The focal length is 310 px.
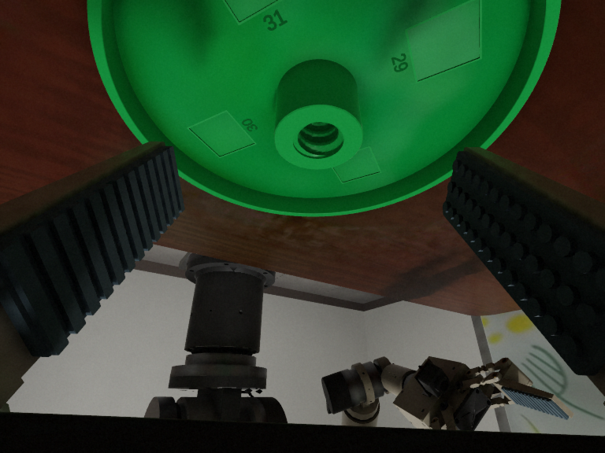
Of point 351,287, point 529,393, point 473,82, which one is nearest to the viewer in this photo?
point 473,82

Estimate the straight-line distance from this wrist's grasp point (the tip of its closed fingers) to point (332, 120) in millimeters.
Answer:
51

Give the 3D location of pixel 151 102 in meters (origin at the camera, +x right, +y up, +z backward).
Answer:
(-0.083, 0.068, -0.172)

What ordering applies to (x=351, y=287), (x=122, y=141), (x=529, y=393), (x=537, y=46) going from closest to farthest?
(x=537, y=46) < (x=122, y=141) < (x=529, y=393) < (x=351, y=287)

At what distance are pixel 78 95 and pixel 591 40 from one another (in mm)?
265

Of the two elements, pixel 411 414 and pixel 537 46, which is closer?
pixel 537 46

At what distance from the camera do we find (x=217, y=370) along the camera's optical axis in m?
0.362

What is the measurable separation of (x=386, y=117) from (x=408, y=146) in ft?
0.102

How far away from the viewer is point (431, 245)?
349 millimetres

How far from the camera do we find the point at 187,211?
28.7 centimetres

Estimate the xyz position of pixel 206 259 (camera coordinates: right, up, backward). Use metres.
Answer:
(-0.131, -0.046, -0.426)

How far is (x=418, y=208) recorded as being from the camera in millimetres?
280

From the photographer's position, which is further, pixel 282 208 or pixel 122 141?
pixel 282 208

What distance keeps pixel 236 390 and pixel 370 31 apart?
0.382m

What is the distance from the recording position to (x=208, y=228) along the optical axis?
315mm

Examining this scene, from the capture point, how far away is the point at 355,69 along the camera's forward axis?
0.154 meters

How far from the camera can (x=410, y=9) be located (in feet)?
0.426

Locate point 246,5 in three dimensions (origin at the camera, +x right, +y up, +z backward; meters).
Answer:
(-0.023, 0.092, -0.130)

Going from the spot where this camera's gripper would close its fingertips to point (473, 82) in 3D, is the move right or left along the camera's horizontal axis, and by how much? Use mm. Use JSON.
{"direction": "right", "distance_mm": 85}

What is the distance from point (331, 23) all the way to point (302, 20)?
0.040 ft

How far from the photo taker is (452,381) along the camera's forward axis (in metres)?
0.350

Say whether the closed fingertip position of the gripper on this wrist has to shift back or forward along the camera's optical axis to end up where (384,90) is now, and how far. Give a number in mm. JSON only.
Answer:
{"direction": "forward", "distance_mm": 64}

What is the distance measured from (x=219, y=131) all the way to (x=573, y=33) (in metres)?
0.185

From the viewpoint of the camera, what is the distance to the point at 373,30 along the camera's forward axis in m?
0.137

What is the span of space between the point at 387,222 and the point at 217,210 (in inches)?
6.40

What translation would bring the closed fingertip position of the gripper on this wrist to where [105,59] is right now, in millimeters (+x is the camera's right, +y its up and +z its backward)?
(-88, 53, -34)

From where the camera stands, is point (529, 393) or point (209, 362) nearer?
point (529, 393)
